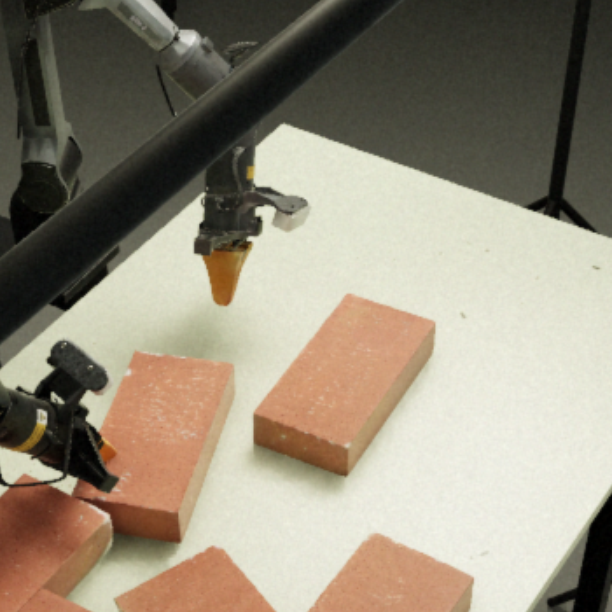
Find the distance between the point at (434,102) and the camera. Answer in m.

around 3.63 m

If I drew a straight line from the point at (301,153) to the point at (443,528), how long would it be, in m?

around 0.73 m

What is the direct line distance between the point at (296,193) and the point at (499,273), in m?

around 0.31 m

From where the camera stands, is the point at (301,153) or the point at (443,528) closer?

the point at (443,528)

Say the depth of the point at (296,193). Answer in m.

around 2.07 m

